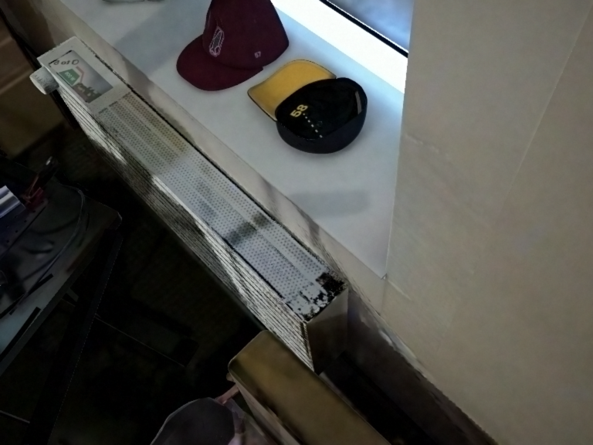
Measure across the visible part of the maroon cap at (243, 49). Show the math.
Actual size ≈ 16.6 cm
Edges: (204, 26), (268, 64)
Size in the image = sqrt((268 - 204)^2 + (64 - 26)^2) = 74 px
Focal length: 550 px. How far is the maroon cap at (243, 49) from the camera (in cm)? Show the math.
Depth = focal length * actual size / size in the image = 550 * 16.6 / 74 = 123.4 cm
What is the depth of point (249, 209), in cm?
123.4
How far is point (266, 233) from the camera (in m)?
1.201
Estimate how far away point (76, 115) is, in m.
1.673
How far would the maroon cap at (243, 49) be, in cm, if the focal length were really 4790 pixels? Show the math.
Depth = focal length * actual size / size in the image = 4790 * 16.6 / 74 = 1074.5 cm
